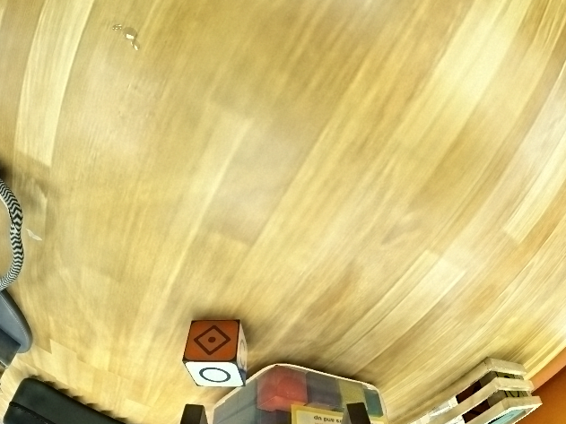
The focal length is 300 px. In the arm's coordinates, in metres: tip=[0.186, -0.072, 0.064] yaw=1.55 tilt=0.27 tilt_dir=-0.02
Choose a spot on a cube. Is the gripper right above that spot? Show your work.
Cube: at (223, 349)
Going straight down, the gripper lands at: (273, 303)
Offset right in the image ≈ -0.027 m
Offset up in the image ≈ -0.014 m
Image right, in the arm's axes = (cos(yaw), sin(yaw)) = (cos(1.55), sin(1.55)) = (0.021, 1.000)
Image up, in the arm's axes = (-sin(yaw), cos(yaw)) = (-1.000, 0.021)
Move = offset right · image right + offset up · image up = -0.027 · (0.021, 1.000) + (-0.014) · (-1.000, 0.021) = (0.013, -0.027) m
New position = tip + move = (0.186, -0.072) + (0.013, -0.027) = (0.199, -0.099) m
Distance to move = √(0.013² + (-0.027)²) = 0.030 m
Lined up (within 0.02 m)? 0.030 ≥ 0.02, so no
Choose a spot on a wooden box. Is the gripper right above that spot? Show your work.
Wooden box: at (495, 400)
Going straight down, the gripper lands at: (273, 303)
Offset right in the image ≈ 0.198 m
Offset up in the image ≈ -0.112 m
Image right, in the arm's axes = (cos(yaw), sin(yaw)) = (cos(1.55), sin(1.55)) = (0.021, 1.000)
Image up, in the arm's axes = (-sin(yaw), cos(yaw)) = (-1.000, 0.021)
Move = offset right · image right + offset up · image up = 0.198 · (0.021, 1.000) + (-0.112) · (-1.000, 0.021) = (0.116, 0.196) m
New position = tip + move = (0.186, -0.072) + (0.116, 0.196) = (0.302, 0.124) m
Distance to move = √(0.116² + 0.196²) = 0.228 m
Lined up (within 0.02 m)? 0.228 ≥ 0.02, so no
